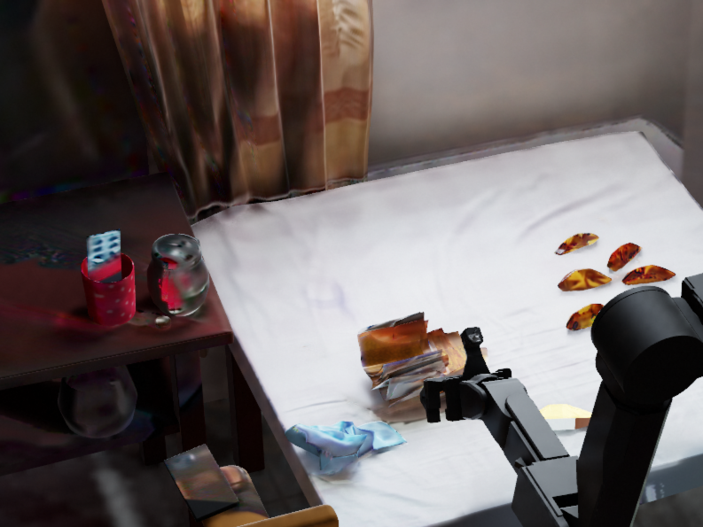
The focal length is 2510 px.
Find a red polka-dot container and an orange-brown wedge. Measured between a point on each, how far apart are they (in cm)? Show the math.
Red polka-dot container: at (105, 306), depth ≈ 417.8 cm
Orange-brown wedge: at (643, 274), depth ≈ 438.8 cm
Difference in the image plane ≈ 92.3 cm
Depth difference = 438.8 - 417.8 = 21.0 cm
Distance = sqrt(difference in the image plane^2 + depth difference^2) = sqrt(92.3^2 + 21.0^2) = 94.7 cm
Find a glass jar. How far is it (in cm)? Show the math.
Location: (175, 254)
Edges: (178, 233), (178, 316)
Size in the image = 316 - 233 = 83 px
Physical size ≈ 13.8 cm
Depth = focal length * physical size / size in the image = 2510 * 13.8 / 83 = 417.3 cm
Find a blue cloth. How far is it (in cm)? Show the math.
Location: (336, 445)
Edges: (300, 447), (405, 440)
Size in the image = sqrt((405 - 300)^2 + (447 - 440)^2) = 105 px
Physical size ≈ 17.3 cm
Depth = focal length * physical size / size in the image = 2510 * 17.3 / 105 = 413.6 cm
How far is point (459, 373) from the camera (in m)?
4.141
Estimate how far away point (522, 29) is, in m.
4.679
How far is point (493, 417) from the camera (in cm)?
371.6
